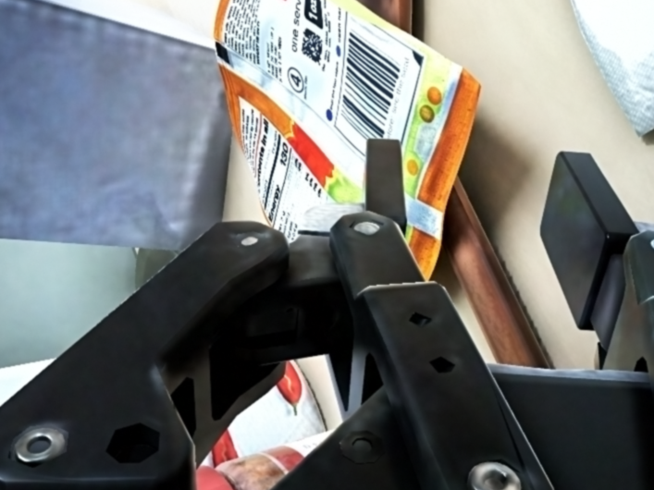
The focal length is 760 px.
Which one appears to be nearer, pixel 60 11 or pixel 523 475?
pixel 523 475

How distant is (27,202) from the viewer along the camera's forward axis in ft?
1.189

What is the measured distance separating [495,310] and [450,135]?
0.061 m

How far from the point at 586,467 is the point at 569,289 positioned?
2.69 inches

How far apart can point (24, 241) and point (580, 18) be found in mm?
425

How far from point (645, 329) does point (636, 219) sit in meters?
0.119

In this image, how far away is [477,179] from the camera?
26.2cm

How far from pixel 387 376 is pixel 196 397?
3.0 centimetres

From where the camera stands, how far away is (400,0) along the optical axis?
0.265 meters

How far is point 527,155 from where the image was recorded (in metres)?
0.243

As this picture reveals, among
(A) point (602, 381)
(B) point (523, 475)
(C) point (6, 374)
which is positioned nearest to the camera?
(B) point (523, 475)

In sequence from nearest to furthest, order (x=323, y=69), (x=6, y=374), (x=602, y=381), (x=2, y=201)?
(x=602, y=381) < (x=323, y=69) < (x=6, y=374) < (x=2, y=201)

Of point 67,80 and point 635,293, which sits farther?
point 67,80

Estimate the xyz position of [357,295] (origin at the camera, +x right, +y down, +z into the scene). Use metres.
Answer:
(0.004, 0.007, 0.107)

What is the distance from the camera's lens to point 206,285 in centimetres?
10.8

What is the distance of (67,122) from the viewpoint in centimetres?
35.5

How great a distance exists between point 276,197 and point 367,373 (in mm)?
225

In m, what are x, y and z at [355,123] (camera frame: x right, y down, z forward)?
(0.010, -0.041, 0.257)

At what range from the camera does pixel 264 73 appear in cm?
29.7

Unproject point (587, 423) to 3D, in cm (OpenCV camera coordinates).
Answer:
(3.2, 2.2, 9.1)

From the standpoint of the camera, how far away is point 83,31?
0.341 m

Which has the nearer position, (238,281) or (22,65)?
(238,281)

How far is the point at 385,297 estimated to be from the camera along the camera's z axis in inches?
3.93
